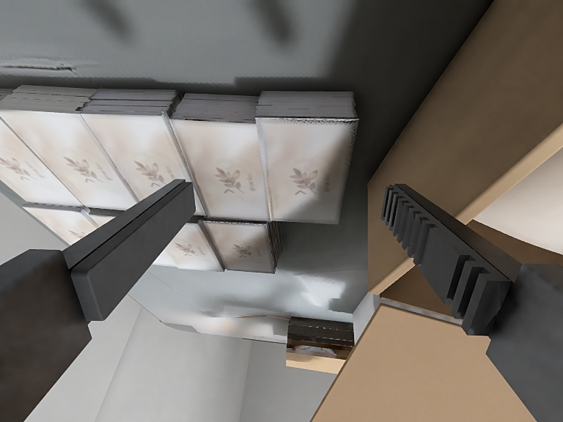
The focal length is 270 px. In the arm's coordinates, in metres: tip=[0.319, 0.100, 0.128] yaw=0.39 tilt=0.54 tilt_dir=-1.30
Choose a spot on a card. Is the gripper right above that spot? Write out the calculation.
Card: at (300, 171)
Going straight down, the gripper lands at: (302, 79)
Gap right in the image ≈ 0.002 m
Gap up in the image ≈ -0.042 m
Image right, in the arm's axes = (cos(yaw), sin(yaw)) = (cos(0.39), sin(0.39)) = (0.925, 0.380)
Image up, in the arm's axes = (-sin(yaw), cos(yaw)) = (-0.380, 0.925)
Move = gap right * image right + gap up * image up = 0.002 * (0.925, 0.380) + (-0.042) * (-0.380, 0.925) = (0.018, -0.038) m
Target = tip + move = (0.319, 0.100) + (0.018, -0.038) = (0.337, 0.062) m
Length of the move = sqrt(0.018^2 + (-0.038)^2) = 0.042 m
Lined up (within 0.02 m)? 0.042 >= 0.02, so no
